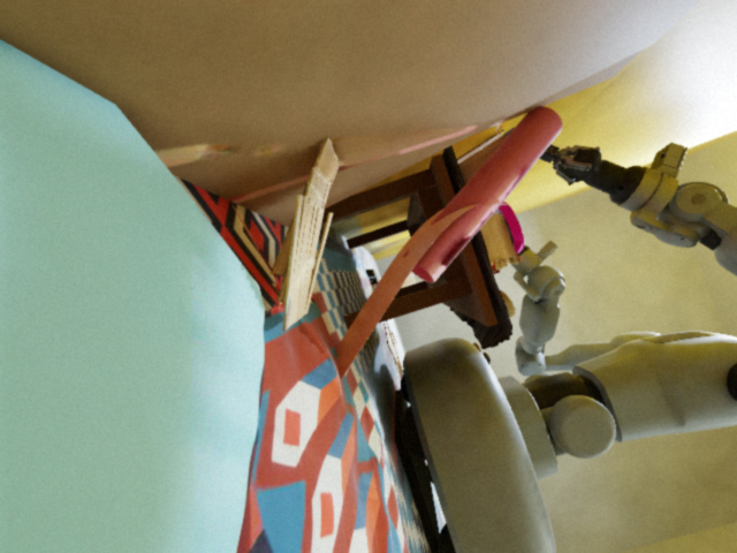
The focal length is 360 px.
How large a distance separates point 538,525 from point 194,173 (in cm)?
85.3

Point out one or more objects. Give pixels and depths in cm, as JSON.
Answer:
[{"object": "stick panel", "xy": [317, 180], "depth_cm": 31.7}]

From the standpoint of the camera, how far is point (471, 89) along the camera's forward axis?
1.174 ft

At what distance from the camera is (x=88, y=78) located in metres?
0.156

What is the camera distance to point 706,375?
81.9 centimetres

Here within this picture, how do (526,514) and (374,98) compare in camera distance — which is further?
(526,514)

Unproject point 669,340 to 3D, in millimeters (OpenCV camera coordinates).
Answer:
(776, 165, 916)

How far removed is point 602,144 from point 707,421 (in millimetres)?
862

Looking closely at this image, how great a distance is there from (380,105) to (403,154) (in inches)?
6.22

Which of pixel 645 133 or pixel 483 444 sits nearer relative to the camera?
pixel 483 444

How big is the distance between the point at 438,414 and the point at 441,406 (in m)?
0.018

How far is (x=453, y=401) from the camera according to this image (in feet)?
2.494

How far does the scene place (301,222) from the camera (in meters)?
0.302

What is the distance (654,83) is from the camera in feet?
2.349

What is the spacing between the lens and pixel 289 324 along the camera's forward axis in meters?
0.320

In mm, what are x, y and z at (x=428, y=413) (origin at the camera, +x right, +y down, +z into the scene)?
(130, 293, 763)

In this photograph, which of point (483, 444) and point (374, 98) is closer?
point (374, 98)

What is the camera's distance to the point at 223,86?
19.9cm
